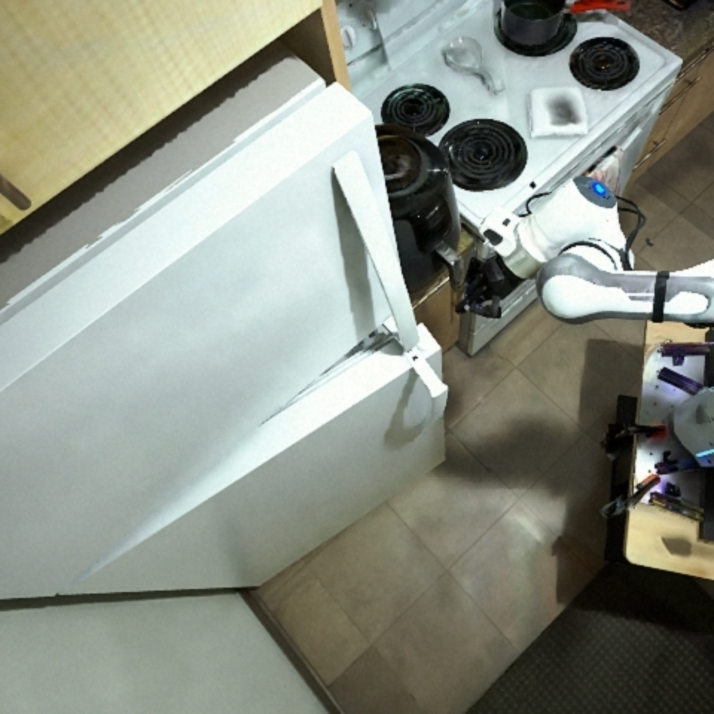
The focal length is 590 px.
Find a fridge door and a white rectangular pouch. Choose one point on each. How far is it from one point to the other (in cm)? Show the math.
Fridge door: at (299, 220), depth ≈ 67.9 cm
White rectangular pouch: at (555, 106), depth ≈ 153.5 cm
Difference in the image plane ≈ 72.1 cm
Depth difference = 153.5 - 67.9 = 85.6 cm
Distance = √(difference in the image plane² + depth difference²) = √(72.1² + 85.6²) = 111.9 cm
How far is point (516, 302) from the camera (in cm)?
219.4
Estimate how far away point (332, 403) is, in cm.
104.3
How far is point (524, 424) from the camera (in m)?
2.186
